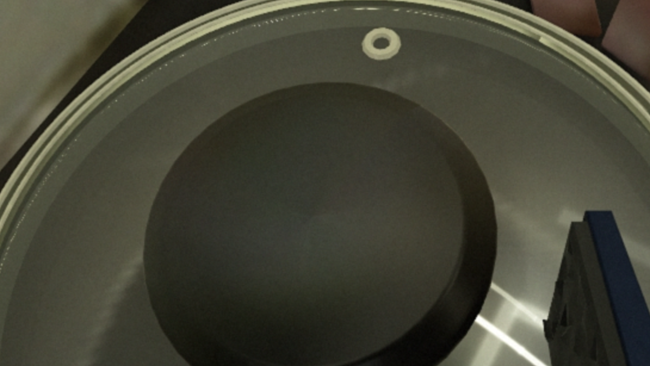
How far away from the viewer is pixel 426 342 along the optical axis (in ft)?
0.390

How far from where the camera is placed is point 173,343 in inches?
4.97

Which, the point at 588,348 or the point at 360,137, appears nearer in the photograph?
the point at 588,348

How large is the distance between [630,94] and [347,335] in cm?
8.6

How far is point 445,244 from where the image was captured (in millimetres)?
124

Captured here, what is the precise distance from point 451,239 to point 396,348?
19 mm

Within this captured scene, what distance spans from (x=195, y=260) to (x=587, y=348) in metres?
0.060

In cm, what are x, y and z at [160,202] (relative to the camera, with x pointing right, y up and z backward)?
(-2.7, -0.3, -13.7)

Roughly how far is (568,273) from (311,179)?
4.3 centimetres

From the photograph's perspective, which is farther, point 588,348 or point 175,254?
point 175,254

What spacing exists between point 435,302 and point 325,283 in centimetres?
1.7

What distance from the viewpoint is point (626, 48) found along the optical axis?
180 millimetres

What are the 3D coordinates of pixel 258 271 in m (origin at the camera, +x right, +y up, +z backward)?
(-0.010, -0.014, -0.126)

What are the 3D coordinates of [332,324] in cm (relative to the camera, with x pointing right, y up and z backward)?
(0.1, -2.1, -12.1)

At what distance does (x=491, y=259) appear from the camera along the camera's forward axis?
4.92 inches

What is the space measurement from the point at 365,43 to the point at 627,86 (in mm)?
57

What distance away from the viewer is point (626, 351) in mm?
96

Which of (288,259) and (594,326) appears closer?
(594,326)

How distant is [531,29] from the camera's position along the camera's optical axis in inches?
6.98

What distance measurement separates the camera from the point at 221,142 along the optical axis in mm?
138

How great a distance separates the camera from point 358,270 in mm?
124
